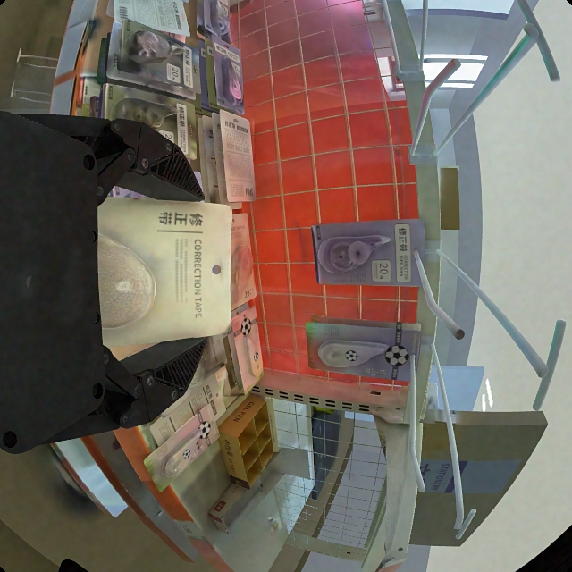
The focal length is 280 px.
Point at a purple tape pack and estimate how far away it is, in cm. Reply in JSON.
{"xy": [369, 246], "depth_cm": 33.0}
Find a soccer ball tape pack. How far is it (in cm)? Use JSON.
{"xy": [385, 348], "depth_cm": 33.9}
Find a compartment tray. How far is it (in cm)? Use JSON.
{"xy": [251, 450], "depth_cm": 53.5}
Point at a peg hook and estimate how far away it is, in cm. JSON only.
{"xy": [416, 156], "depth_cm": 29.7}
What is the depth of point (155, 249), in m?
0.161
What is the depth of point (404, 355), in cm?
33.8
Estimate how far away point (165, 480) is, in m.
0.321
